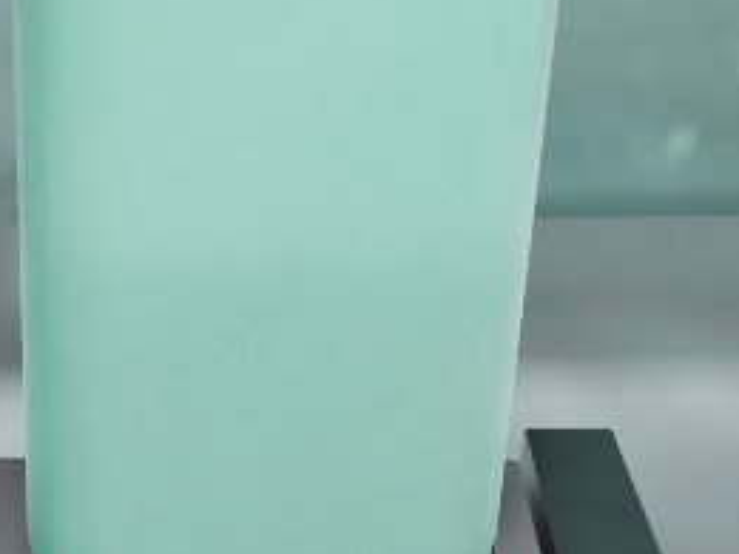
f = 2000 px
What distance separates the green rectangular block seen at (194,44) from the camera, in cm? 7.2
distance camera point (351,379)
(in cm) 8.1
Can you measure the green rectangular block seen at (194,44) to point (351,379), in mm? 16
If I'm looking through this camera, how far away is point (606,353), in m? 0.235
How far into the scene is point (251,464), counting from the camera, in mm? 83
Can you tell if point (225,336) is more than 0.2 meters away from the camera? No.
